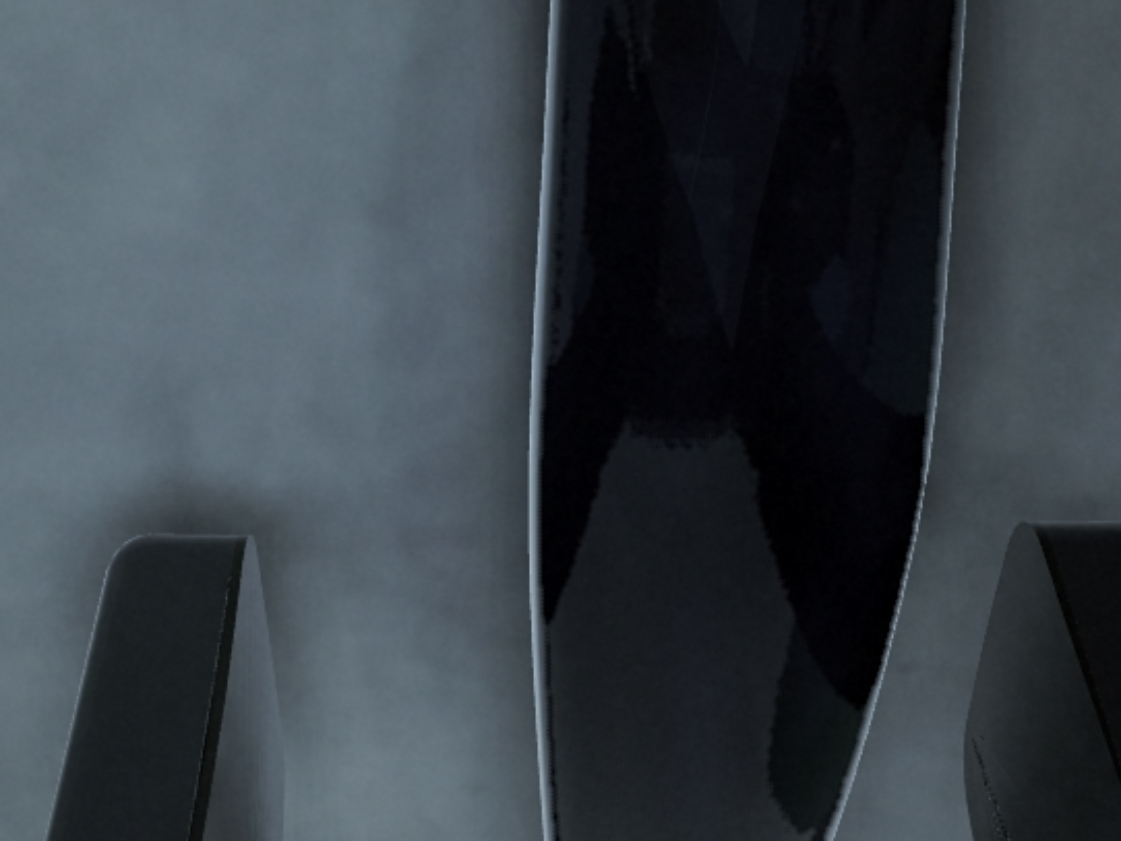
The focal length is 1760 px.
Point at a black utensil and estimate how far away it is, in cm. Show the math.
Position in the image: (679, 556)
Edge pixels: (534, 339), (941, 360)
Size in pixels = √((941 − 534)² + (360 − 339)²) = 408 px
True size ≈ 1.8 cm
Depth = focal length × true size / size in pixels = 1760 × 1.8 / 408 = 7.8 cm
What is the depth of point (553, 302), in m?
0.071
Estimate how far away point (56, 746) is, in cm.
11.2
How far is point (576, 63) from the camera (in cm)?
6.5
